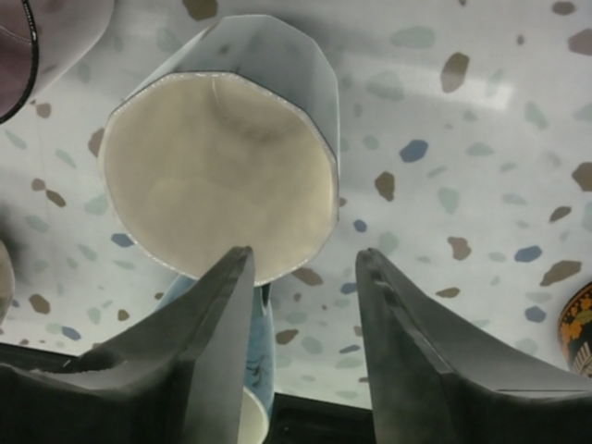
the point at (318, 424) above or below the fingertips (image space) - Below.
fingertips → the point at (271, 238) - 2.9 inches.
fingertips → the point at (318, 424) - 12.1 inches.
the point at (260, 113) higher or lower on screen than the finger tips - Higher.
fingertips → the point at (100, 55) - 7.3 inches.
